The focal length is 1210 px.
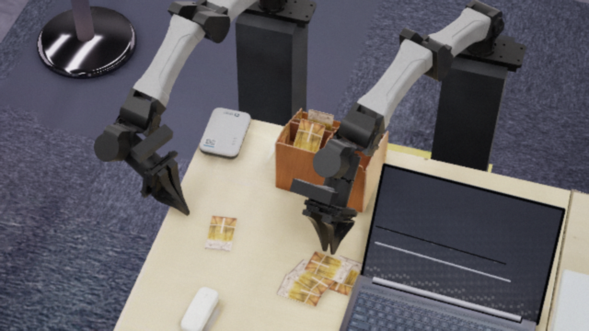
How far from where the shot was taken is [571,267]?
2424mm

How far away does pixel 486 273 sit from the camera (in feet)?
7.667

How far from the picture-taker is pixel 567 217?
2.505m

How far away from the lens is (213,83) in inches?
148.61

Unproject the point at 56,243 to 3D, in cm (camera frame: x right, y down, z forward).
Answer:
(-66.6, 21.8, 337.6)

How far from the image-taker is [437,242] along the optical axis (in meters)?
2.353

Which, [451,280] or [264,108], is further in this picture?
[264,108]

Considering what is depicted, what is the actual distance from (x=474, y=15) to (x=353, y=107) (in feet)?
1.470

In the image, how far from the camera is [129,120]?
246.6 centimetres

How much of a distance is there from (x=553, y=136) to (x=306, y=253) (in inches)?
56.89

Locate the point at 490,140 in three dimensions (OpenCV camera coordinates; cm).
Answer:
(46.8, -6.1, 288.8)

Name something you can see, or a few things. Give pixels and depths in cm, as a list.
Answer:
- yellow card (329,271): 240.4 cm
- belt posts (114,41): 384.4 cm
- white rounded slab (226,142): 259.5 cm

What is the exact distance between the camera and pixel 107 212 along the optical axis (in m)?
3.446

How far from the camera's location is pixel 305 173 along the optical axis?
97.51 inches

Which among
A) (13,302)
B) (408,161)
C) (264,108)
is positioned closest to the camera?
(408,161)

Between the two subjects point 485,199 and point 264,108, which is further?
point 264,108

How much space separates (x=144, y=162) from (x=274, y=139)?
0.325m

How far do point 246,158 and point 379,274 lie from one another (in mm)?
418
